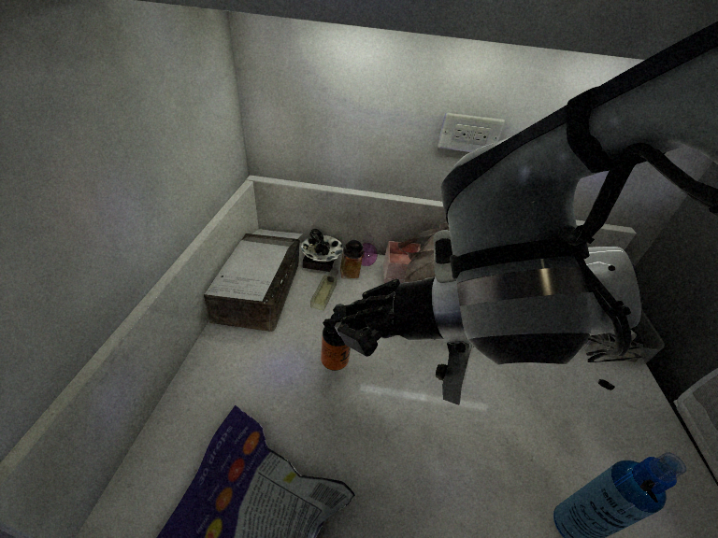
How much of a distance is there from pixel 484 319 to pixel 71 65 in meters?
0.436

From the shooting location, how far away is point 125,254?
43.4 cm

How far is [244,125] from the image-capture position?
71.5 centimetres

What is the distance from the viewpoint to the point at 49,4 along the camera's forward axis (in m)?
0.299

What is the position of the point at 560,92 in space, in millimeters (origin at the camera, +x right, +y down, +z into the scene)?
(351, -309, 605)

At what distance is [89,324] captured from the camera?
0.393 meters

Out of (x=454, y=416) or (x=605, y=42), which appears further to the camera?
(x=454, y=416)

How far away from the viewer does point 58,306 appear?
0.351 metres

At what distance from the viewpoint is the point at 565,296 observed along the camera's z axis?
0.786 ft

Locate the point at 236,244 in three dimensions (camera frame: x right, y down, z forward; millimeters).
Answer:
(-256, -52, 724)

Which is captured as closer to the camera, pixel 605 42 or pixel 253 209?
pixel 605 42

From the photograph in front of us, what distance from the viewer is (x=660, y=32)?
0.995ft

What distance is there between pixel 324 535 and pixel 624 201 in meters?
0.803

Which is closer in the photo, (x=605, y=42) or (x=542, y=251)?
(x=542, y=251)

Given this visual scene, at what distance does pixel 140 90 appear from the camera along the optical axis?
419mm

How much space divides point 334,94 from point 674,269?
2.394ft

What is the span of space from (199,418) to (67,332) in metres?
0.222
